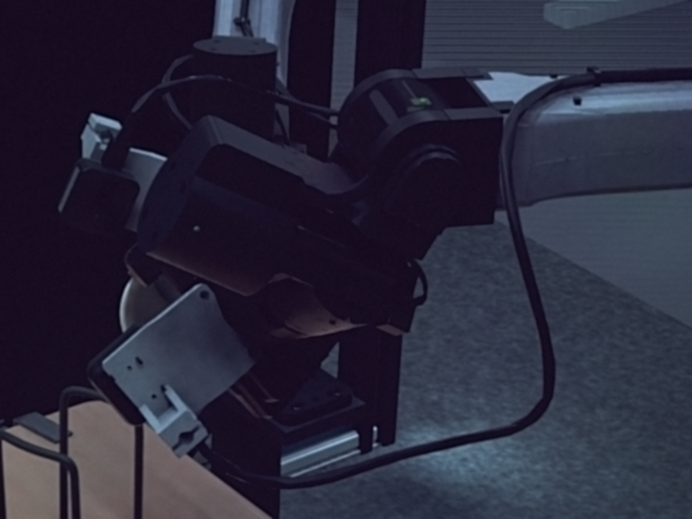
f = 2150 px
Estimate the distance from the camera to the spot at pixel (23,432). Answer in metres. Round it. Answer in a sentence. The camera is separated from the spot at pixel (23,432) by 1.7 m.
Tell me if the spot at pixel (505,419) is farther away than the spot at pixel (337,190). yes
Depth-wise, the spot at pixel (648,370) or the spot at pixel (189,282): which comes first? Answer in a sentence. Of the two, the spot at pixel (648,370) and the spot at pixel (189,282), the one nearest the camera is the spot at pixel (189,282).
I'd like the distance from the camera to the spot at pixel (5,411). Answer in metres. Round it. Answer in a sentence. From where the picture was taken, the spot at pixel (5,411) is about 2.8 m away.
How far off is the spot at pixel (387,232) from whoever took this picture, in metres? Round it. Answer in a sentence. The range from the camera to the spot at pixel (387,232) is 1.0 m.
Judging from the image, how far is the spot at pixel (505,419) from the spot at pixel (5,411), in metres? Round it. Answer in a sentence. The spot at pixel (505,419) and the spot at pixel (5,411) are 0.7 m apart.
